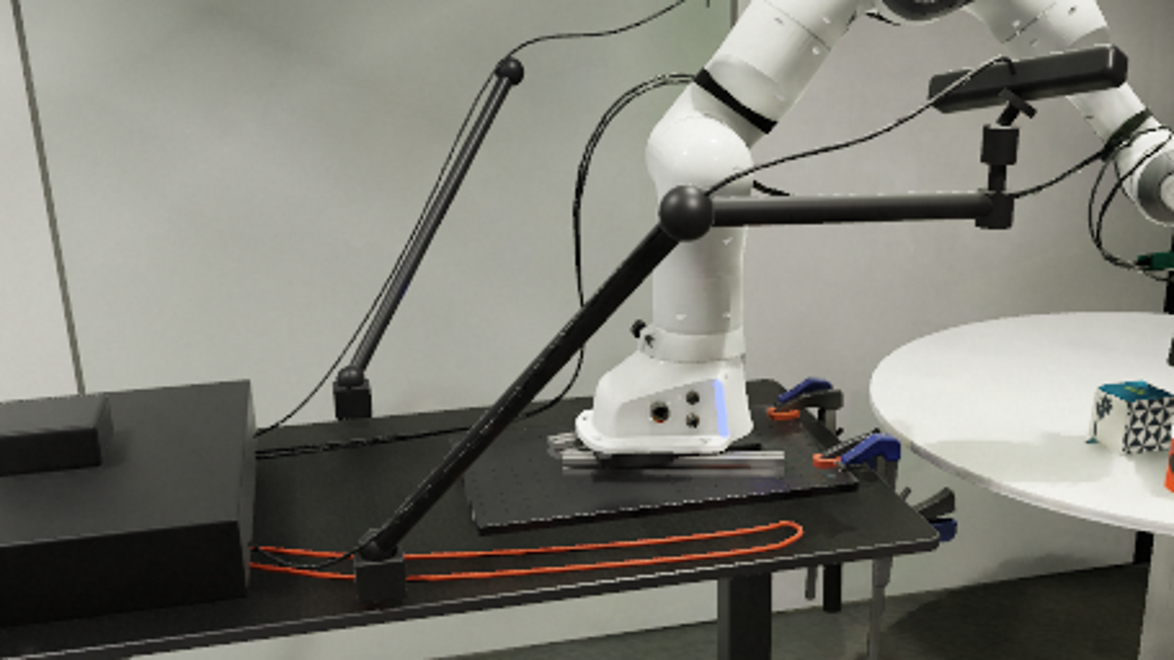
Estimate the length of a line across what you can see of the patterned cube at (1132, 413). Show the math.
True size ≈ 10.8 cm
Edge pixels: (1127, 455), (1136, 381)
Size in pixels = sqrt((1136 - 1127)^2 + (455 - 381)^2) = 75 px
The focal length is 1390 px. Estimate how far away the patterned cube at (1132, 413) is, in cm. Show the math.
Depth = focal length * true size / size in pixels = 1390 * 10.8 / 75 = 200.2 cm
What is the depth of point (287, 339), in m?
2.545
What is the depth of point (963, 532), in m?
3.073
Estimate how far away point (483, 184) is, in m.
2.542
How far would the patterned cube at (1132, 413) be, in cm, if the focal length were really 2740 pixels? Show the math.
Depth = focal length * true size / size in pixels = 2740 * 10.8 / 75 = 394.6 cm
